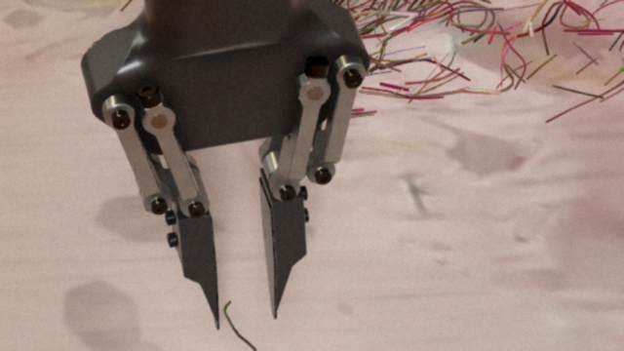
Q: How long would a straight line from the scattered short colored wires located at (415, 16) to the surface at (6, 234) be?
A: 20.6 centimetres
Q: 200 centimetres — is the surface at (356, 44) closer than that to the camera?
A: Yes
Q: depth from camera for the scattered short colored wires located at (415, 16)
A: 106.3 centimetres
